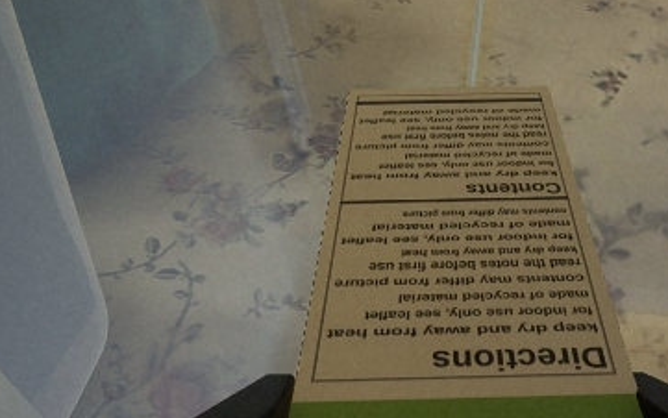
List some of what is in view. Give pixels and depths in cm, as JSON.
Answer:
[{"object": "small carton", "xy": [408, 383], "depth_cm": 9.6}]

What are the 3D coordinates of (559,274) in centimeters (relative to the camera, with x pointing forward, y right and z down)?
(11.2, 3.5, 1.0)

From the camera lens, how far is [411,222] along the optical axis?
0.414ft

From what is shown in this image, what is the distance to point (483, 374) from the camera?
0.315 ft

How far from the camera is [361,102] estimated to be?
166mm

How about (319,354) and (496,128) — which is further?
(496,128)

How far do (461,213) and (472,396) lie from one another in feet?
0.14

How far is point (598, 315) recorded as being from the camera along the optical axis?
104 millimetres

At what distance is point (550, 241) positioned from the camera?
0.393 ft

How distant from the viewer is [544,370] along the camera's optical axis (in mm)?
96

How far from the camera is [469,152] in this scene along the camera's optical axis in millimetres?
145

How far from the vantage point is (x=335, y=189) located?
136mm

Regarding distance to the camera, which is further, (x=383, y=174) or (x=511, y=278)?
(x=383, y=174)

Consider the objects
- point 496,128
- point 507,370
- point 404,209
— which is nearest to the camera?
point 507,370

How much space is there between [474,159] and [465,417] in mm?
64

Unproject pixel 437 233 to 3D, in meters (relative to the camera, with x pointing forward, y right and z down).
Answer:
(0.123, 0.018, 0.004)
